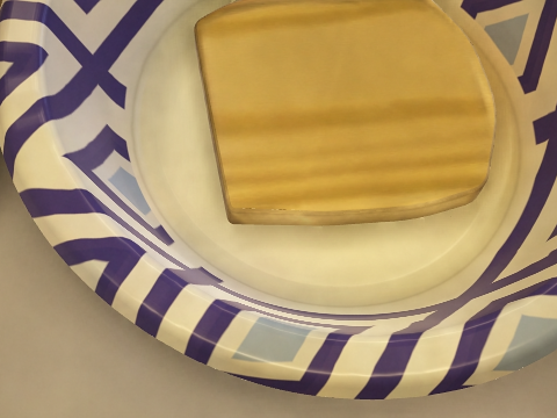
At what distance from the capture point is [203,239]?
0.649 ft

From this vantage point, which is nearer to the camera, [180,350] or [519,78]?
[180,350]

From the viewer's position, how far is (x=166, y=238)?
19.0cm

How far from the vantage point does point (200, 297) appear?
15.6cm

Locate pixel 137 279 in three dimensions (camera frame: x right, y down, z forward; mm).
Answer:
(-26, 13, 157)

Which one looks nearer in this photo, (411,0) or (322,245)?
(322,245)

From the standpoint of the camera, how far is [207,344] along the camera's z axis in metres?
0.154

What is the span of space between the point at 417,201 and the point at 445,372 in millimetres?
55

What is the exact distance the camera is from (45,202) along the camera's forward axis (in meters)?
0.162

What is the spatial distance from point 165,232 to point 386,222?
2.08 inches

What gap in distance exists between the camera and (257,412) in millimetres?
185

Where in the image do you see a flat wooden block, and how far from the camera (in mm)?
(305, 139), 205 mm

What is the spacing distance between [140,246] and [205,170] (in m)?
0.048

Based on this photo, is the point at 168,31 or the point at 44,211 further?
the point at 168,31

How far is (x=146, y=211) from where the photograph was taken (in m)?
0.193

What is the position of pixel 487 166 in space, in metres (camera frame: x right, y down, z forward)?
(0.051, -0.010, 0.206)

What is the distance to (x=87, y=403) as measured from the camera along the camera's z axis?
18.3cm
